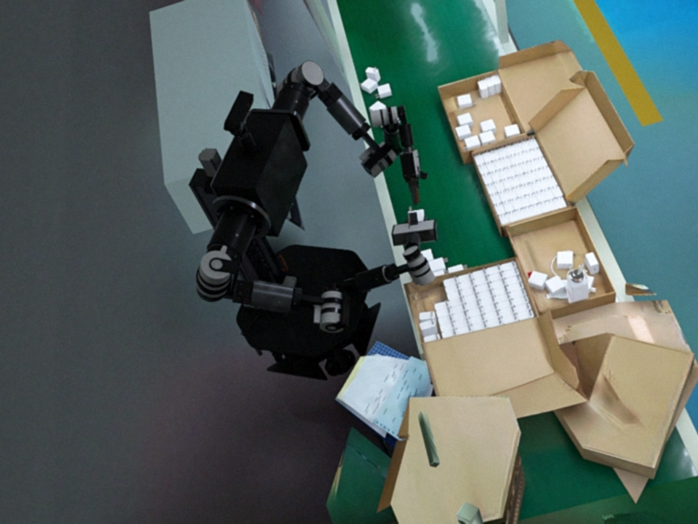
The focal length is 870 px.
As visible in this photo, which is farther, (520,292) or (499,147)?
(499,147)

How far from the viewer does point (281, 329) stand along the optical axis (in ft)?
11.530

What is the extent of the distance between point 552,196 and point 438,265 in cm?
47.3

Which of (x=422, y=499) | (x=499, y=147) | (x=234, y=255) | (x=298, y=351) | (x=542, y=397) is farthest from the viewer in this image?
(x=298, y=351)

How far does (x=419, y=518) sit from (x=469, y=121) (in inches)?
64.42

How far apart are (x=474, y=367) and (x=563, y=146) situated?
0.930m

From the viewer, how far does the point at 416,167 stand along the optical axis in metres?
2.914

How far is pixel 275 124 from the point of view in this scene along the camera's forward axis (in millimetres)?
2910

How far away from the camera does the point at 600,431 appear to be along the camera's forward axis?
2474mm

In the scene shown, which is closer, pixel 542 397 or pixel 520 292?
pixel 542 397

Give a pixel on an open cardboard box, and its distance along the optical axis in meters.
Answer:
[582,139], 3.040 meters

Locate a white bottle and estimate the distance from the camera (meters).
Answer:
[577,279], 2.689 meters

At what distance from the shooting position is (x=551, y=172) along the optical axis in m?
3.126

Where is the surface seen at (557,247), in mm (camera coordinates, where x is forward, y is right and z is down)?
(2974, 710, -48)

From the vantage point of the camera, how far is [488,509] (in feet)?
7.602

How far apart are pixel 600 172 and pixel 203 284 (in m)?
1.344

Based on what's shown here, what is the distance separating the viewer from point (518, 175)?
3.141 metres

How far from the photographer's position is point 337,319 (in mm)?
2784

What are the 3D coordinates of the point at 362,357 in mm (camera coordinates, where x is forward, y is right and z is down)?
(2815, 43, 309)
